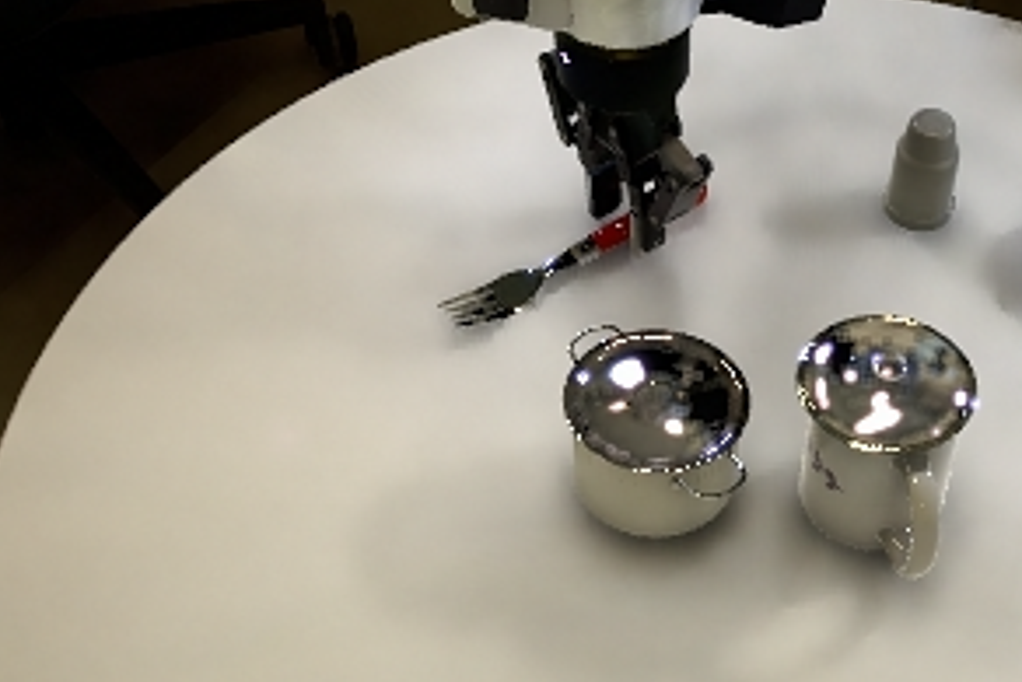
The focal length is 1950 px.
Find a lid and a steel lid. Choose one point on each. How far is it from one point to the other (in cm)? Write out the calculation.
Lid: pixel (642, 386), depth ≈ 102.7 cm
Steel lid: pixel (887, 393), depth ≈ 100.4 cm
Gap across the image ≈ 12.8 cm
Depth gap = 102.7 - 100.4 = 2.3 cm
Distance = √(gap across the image² + depth gap²) = √(12.8² + 2.3²) = 13.0 cm
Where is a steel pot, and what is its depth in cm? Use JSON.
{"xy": [684, 512], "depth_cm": 105.2}
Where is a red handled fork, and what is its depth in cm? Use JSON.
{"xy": [526, 281], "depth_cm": 116.4}
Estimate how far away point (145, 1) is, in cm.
237.5
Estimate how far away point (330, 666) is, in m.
1.005
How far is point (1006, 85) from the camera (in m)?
1.313
